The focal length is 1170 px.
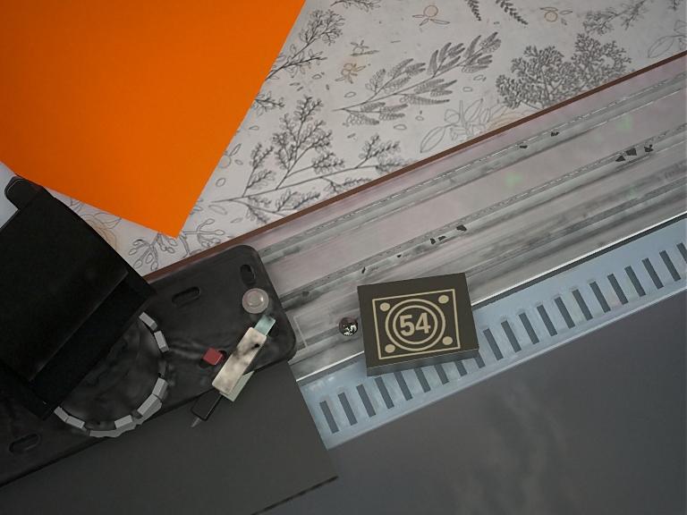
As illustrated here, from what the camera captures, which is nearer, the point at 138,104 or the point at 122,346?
the point at 122,346

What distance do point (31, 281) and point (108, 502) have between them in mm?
160

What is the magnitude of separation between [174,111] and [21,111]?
9.4 cm

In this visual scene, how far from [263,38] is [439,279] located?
0.647 feet

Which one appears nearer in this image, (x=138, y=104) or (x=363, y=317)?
(x=363, y=317)

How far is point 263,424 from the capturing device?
62.6 centimetres

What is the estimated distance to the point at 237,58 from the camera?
717mm

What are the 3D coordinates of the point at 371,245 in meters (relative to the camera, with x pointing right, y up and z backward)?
(0.016, 0.007, -0.670)

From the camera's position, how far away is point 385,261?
2.218 feet

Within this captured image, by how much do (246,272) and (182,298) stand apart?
3.8 centimetres

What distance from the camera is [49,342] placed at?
0.524 meters

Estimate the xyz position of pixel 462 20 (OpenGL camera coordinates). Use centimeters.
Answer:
(7.3, 14.6, -72.1)

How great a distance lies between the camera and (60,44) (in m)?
0.726

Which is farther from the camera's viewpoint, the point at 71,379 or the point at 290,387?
the point at 290,387

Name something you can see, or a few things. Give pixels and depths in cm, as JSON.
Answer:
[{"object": "small black box", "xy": [423, 330], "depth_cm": 62.8}]

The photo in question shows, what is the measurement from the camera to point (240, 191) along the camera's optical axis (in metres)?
0.690

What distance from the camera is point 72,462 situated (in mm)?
623

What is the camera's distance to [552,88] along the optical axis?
0.703 metres
